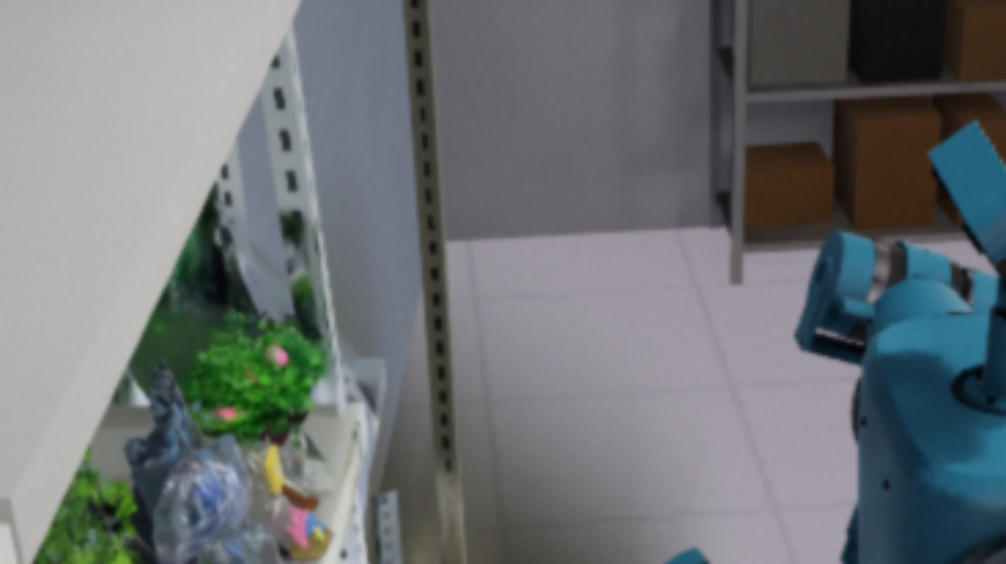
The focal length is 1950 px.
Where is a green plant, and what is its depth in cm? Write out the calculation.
Position in the image: (253, 360)
Opposite edges: (195, 359), (309, 394)
Span in the image = sqrt((309 - 195)^2 + (394 - 359)^2) = 119 px
Real span ≈ 10.9 cm
Distance = focal length * real span / span in the image = 1950 * 10.9 / 119 = 178.6 cm
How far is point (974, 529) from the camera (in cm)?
135.7
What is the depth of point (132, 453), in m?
1.577
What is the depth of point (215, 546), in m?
1.519
